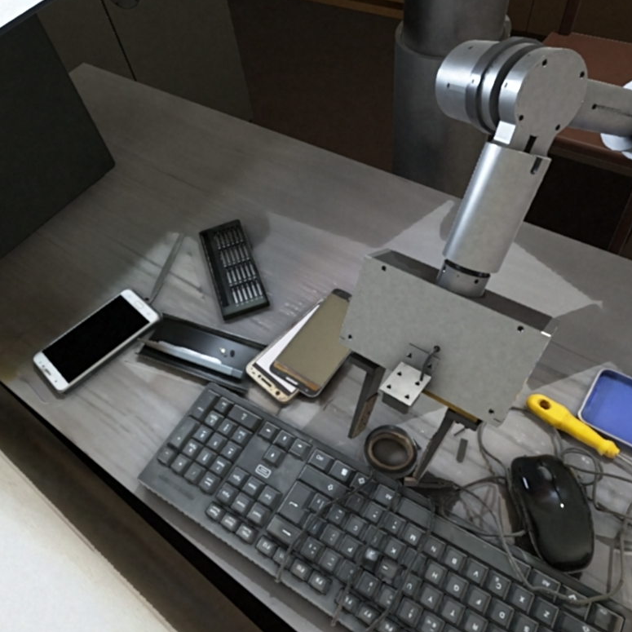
Prompt: The white phone seen at 125,309 and the yellow screwdriver seen at 554,409: distance? Measure in metres.
Response: 0.509

Prompt: Along the viewing direction, how far away is the yellow screwdriver seen at 554,409? Measure in metres.
Response: 0.480

Prompt: What is the longest measurement of the white phone seen at 125,309? Measure in metres.
Response: 0.153

Prompt: So how far is the black computer mouse seen at 537,479 from the black keyboard seen at 341,514? Measure in metres.
Response: 0.176

Prompt: open gripper how much for the black computer mouse? Measure in metres.
Response: 0.053

